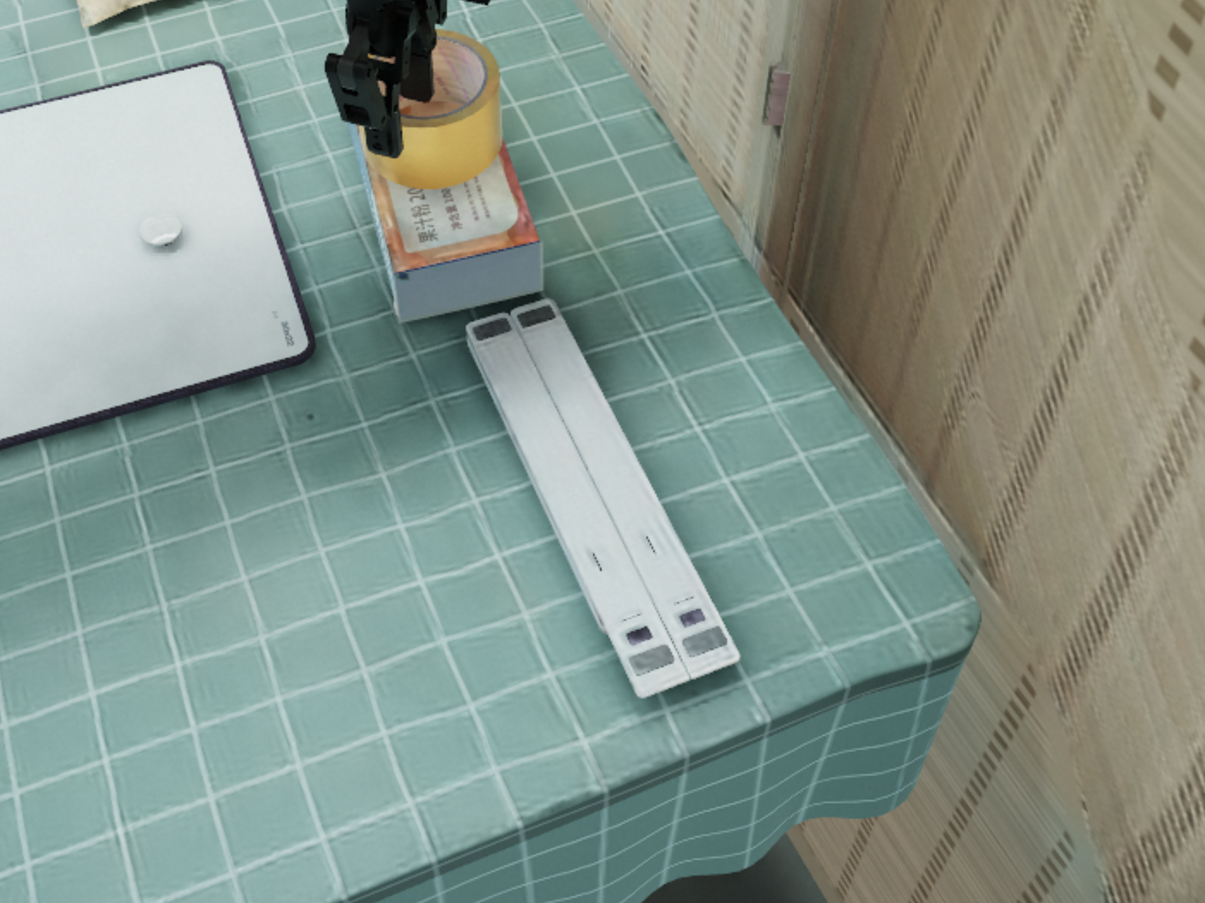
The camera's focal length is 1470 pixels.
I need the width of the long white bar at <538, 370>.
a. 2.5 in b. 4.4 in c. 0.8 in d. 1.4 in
a. 2.5 in
